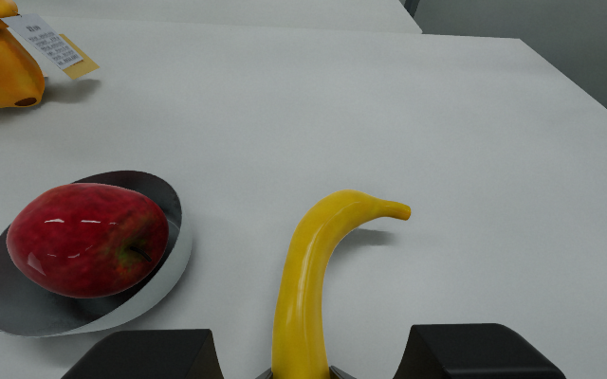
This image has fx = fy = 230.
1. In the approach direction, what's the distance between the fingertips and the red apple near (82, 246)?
1.9 centimetres
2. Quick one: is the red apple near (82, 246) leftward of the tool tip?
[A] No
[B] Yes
[B]
